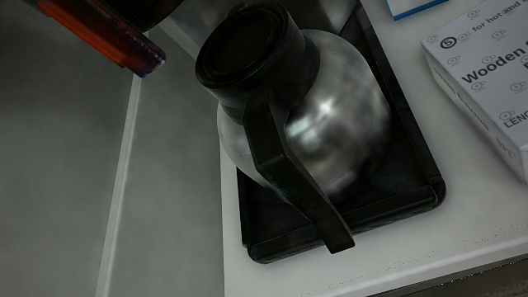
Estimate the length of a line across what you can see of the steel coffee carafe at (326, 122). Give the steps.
Actual size ~ 14.3 cm
Edges: (263, 187), (374, 75)
Size in pixels = sqrt((374 - 263)**2 + (187 - 75)**2) = 158 px
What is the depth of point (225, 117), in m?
0.331
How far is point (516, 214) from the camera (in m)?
0.284
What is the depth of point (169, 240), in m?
0.364
